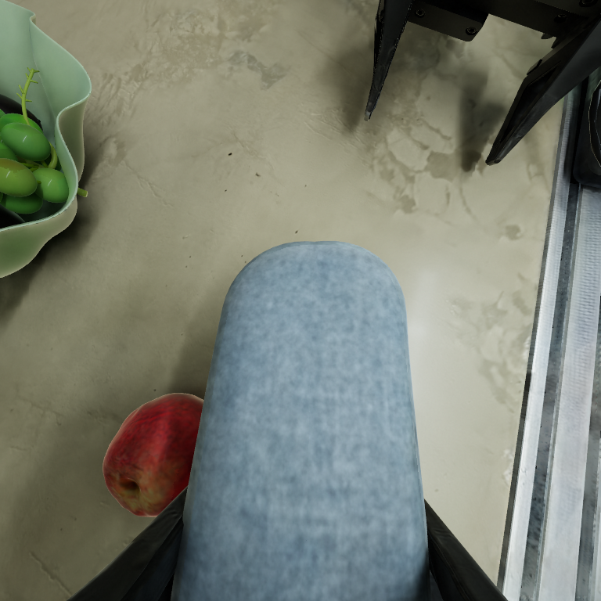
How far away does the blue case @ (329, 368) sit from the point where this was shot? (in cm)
approx. 6.7 cm
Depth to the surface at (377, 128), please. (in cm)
approx. 21.4 cm
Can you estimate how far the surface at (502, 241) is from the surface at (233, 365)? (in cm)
approx. 21.8 cm
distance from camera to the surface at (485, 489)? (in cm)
approx. 15.7 cm
